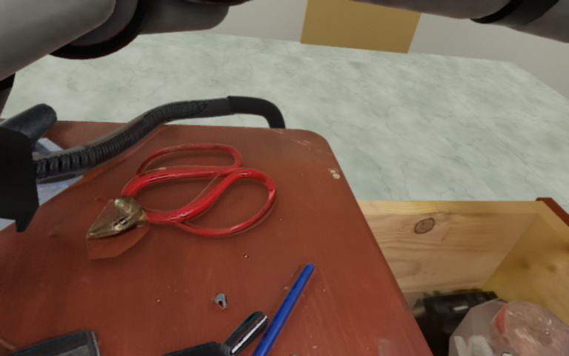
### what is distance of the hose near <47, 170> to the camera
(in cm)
31.0 centimetres

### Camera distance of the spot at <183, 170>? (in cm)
34.9 centimetres

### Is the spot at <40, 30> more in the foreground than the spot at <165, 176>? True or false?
True

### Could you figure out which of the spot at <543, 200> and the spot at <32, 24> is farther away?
The spot at <543, 200>

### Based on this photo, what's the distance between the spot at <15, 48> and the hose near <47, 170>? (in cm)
19.1 centimetres

